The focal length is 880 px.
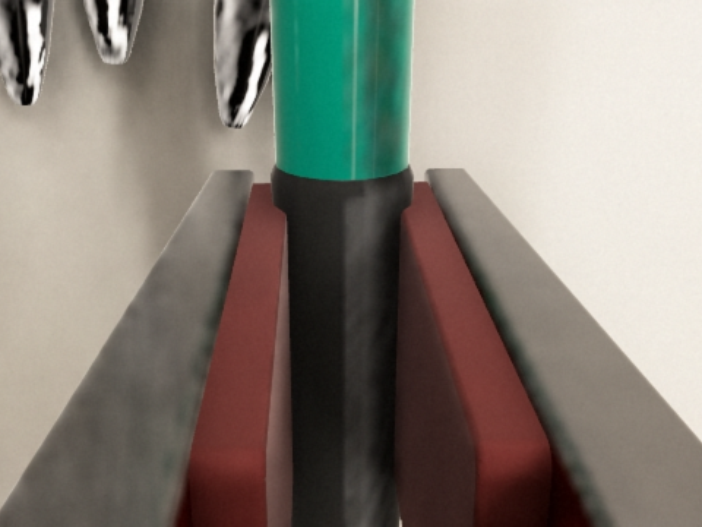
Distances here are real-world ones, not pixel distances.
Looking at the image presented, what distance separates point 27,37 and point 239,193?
0.159ft

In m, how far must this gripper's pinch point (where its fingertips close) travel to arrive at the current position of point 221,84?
0.039

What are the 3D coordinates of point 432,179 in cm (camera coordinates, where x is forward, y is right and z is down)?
(7.1, 0.7, -0.7)

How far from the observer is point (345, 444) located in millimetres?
70

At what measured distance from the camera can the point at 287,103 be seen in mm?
62

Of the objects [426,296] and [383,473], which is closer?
[426,296]

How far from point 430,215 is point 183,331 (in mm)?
26

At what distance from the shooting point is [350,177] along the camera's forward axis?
0.203 ft

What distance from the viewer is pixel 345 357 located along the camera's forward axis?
67 millimetres

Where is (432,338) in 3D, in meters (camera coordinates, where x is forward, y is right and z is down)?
(0.048, 0.004, 0.004)

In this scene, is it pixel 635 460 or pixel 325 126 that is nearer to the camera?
pixel 635 460

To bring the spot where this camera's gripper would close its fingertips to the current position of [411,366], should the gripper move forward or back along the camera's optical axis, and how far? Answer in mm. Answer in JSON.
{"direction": "back", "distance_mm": 19}

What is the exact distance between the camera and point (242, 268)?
54 mm

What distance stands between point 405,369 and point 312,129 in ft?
0.060

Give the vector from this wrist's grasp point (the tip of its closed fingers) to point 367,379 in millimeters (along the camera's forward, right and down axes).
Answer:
(-9, 2, 5)

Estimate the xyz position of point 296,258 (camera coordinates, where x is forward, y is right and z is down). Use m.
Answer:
(0.065, -0.004, 0.000)

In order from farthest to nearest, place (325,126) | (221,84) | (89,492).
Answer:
(221,84), (325,126), (89,492)

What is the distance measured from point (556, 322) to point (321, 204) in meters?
0.023

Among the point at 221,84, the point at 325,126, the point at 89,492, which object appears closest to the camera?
the point at 89,492

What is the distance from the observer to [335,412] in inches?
2.70

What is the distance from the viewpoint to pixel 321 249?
64 mm

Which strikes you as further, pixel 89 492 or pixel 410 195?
pixel 410 195

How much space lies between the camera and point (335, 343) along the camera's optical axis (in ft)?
0.218

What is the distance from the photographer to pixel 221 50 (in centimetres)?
10.1
